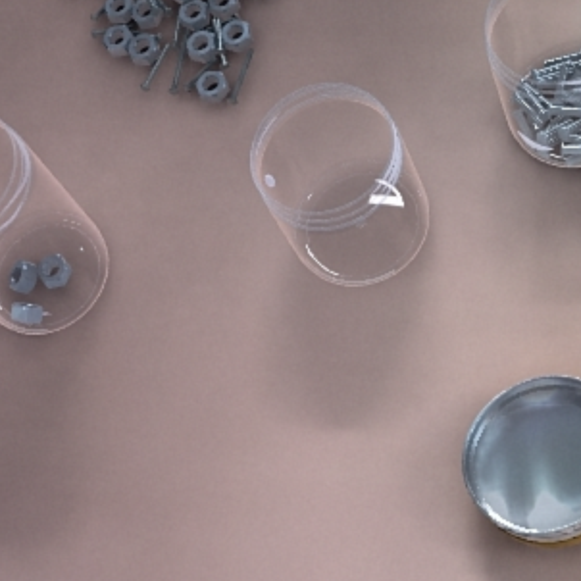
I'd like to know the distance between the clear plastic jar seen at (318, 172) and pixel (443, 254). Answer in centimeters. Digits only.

9.1

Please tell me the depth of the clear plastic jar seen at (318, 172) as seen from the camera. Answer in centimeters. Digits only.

101.8

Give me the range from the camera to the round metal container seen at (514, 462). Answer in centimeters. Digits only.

89.8

